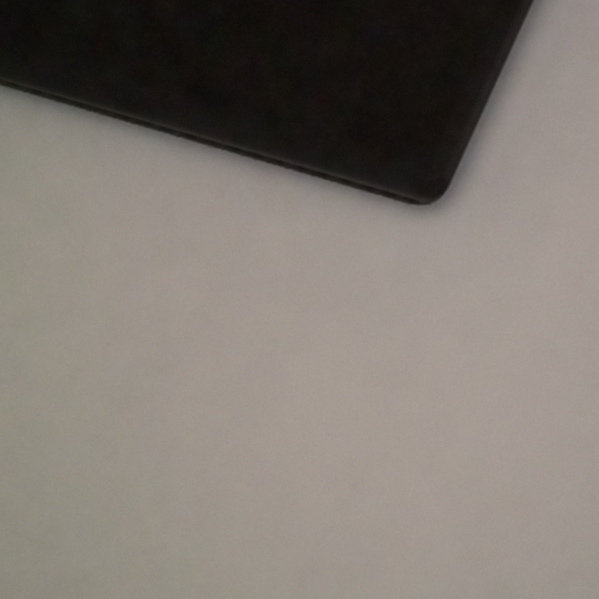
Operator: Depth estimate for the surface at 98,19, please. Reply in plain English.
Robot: It's about 64.8 cm away.
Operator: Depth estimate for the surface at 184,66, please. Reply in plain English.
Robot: It's about 64.0 cm away.
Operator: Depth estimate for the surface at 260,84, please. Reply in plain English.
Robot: It's about 63.6 cm away.
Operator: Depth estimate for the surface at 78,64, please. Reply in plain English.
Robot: It's about 64.2 cm away.
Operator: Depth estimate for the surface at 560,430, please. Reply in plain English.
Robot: It's about 59.8 cm away.
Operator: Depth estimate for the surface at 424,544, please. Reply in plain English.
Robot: It's about 58.6 cm away.
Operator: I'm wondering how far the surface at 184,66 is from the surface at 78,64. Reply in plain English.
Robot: 2.2 cm or so.
